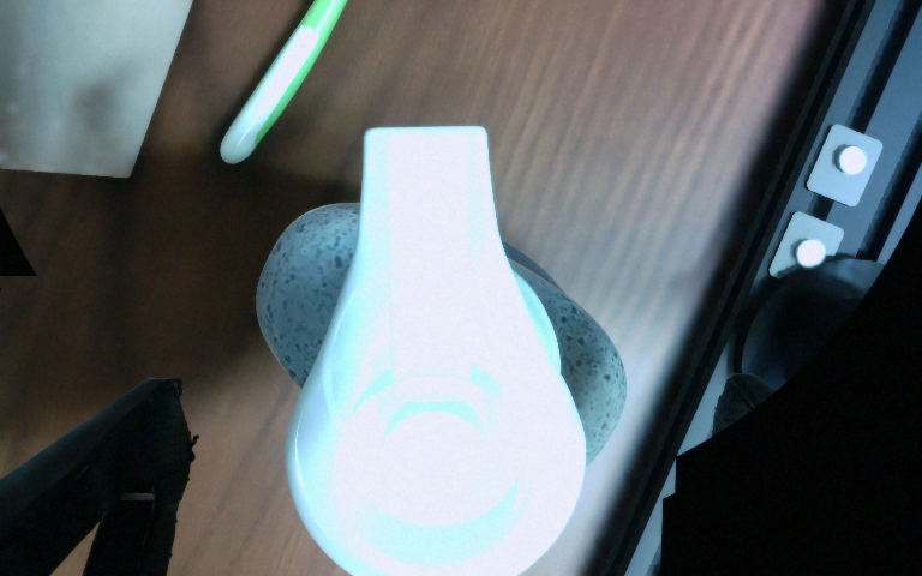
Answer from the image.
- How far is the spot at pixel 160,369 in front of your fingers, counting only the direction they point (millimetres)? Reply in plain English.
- Around 102 millimeters forward.
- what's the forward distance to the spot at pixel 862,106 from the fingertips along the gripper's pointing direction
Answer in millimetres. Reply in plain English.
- I'd say 137 millimeters.
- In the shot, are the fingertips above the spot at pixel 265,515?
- Yes.
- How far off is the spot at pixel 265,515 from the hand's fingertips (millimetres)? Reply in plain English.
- Distance is 169 millimeters.
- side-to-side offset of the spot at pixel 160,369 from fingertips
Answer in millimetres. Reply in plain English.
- About 100 millimeters left.
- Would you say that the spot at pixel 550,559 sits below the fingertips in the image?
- Yes.
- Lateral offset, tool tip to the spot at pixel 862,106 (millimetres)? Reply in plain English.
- That's 126 millimeters right.
